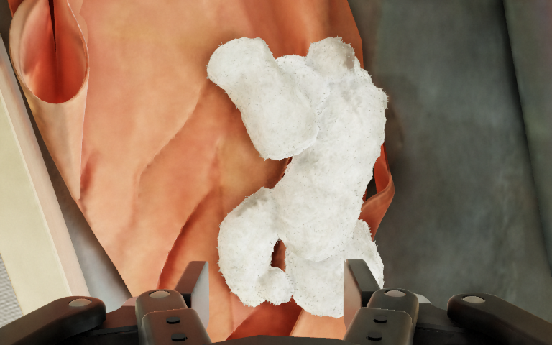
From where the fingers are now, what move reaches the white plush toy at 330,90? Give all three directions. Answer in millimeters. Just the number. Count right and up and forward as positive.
[+33, +70, +162]

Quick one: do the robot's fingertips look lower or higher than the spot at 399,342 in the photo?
higher

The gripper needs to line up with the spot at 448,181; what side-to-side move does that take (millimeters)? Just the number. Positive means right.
+150

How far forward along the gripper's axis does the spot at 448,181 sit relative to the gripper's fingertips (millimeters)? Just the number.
304

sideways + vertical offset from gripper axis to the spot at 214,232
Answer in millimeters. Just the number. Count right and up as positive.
[-41, -23]

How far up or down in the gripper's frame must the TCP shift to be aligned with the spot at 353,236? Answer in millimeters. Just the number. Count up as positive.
-23

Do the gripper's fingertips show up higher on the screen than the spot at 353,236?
no

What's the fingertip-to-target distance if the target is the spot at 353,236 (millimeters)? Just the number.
183

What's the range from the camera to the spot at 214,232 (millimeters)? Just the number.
380

